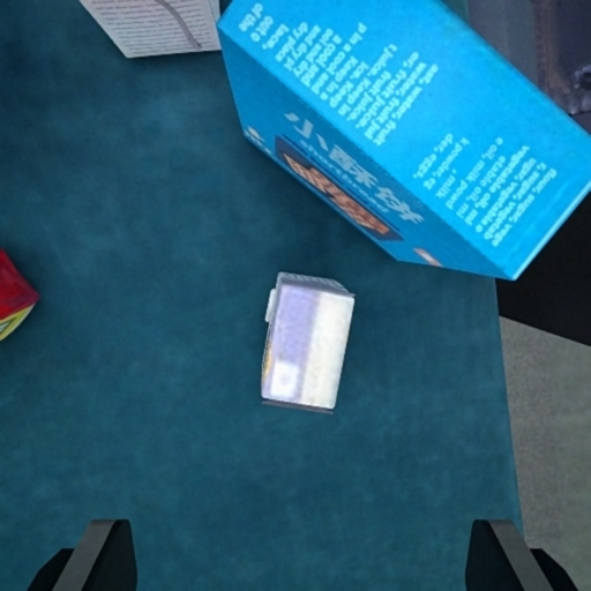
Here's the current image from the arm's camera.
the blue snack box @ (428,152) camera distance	0.161 meters
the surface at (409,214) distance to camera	0.190 meters
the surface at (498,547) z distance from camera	0.088 meters
